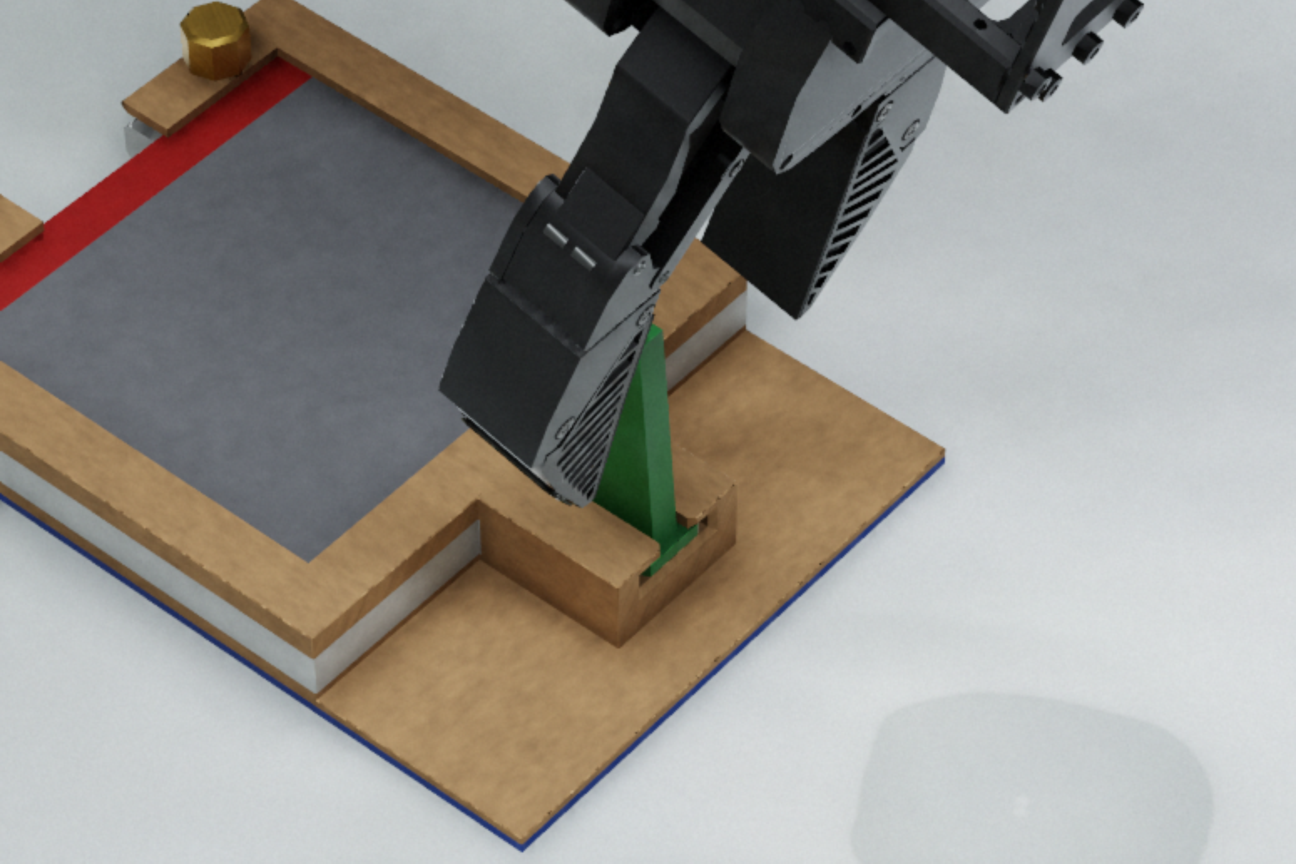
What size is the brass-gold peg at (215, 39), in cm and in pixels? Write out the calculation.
Real size ~ 1.9 cm
Edges: (211, 2), (220, 80)
Size in the image = sqrt((220 - 211)**2 + (80 - 2)**2) = 79 px
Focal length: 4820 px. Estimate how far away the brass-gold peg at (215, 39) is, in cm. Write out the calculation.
Depth = focal length * real size / size in the image = 4820 * 1.9 / 79 = 115.9 cm
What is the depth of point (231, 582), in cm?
102.2
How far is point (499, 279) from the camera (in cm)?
90.8
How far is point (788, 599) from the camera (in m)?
1.052
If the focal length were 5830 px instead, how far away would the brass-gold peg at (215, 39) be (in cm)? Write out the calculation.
Depth = focal length * real size / size in the image = 5830 * 1.9 / 79 = 140.2 cm
